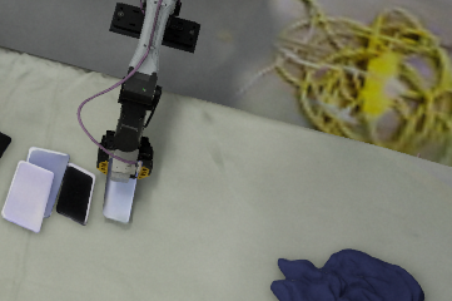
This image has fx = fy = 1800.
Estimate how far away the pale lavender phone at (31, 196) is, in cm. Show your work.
Physical span ≈ 9.1 cm
Edge pixels: (9, 189), (47, 202)
Span in pixels = √((47 - 9)² + (202 - 189)²) = 40 px
Distance = focal length × physical span / span in pixels = 1800 × 9.1 / 40 = 409.5 cm
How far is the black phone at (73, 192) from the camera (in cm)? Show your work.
Physical span ≈ 7.3 cm
Edge pixels: (61, 190), (92, 197)
Span in pixels = √((92 - 61)² + (197 - 190)²) = 32 px
Distance = focal length × physical span / span in pixels = 1800 × 7.3 / 32 = 410.6 cm
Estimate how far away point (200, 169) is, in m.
4.166
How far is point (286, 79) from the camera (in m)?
4.879
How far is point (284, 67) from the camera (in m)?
4.898
